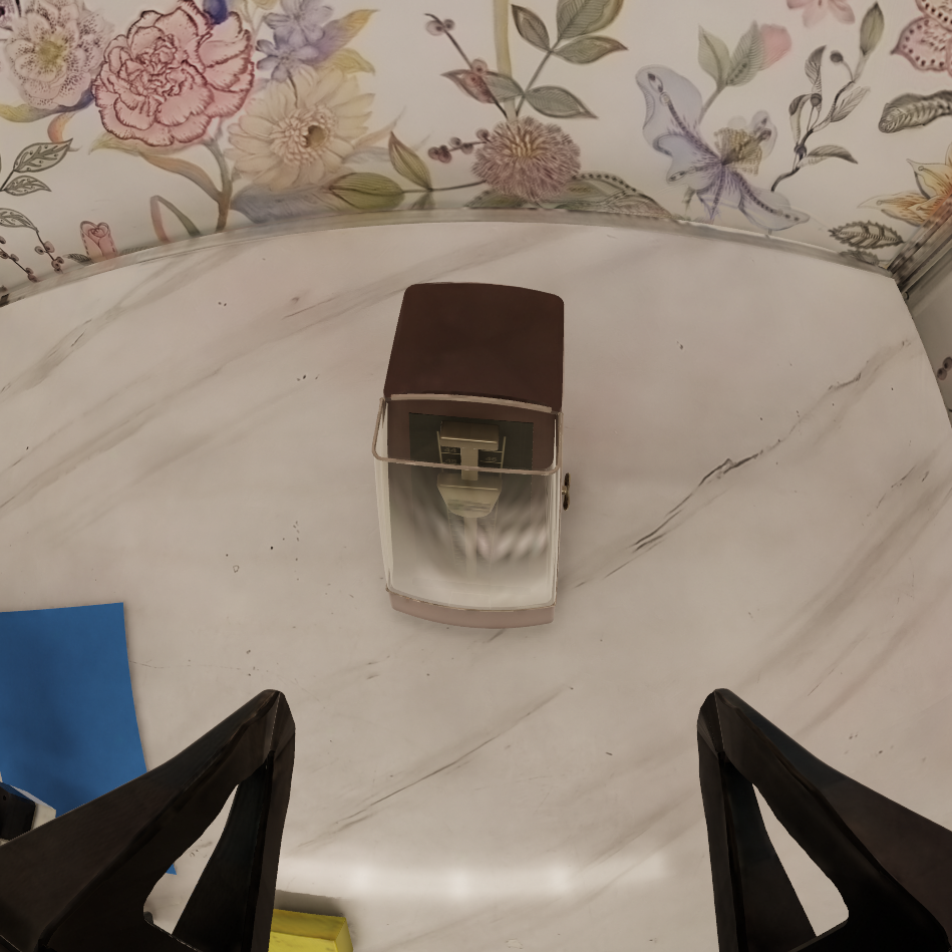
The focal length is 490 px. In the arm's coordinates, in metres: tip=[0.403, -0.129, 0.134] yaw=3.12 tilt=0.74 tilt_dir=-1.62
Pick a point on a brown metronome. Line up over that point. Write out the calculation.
Brown metronome: at (479, 354)
Going straight down, the gripper lands at: (486, 665)
Gap right in the picture ≈ -0.005 m
Gap up in the picture ≈ 0.073 m
Picture right, in the arm's axes = (cos(yaw), sin(yaw)) = (cos(3.12), sin(3.12)) = (-1.000, 0.022)
Picture up, in the arm's axes = (-sin(yaw), cos(yaw)) = (-0.022, -1.000)
Move = gap right × picture right + gap up × picture up = -0.005 × (-1.000, 0.022) + 0.073 × (-0.022, -1.000) = (0.003, -0.073) m
New position = tip + move = (0.403, -0.129) + (0.003, -0.073) = (0.406, -0.202) m
Length of the move = √(0.003² + (-0.073)²) = 0.073 m
Lined up already (within 0.02 m)? 0.073 ≥ 0.02, so no
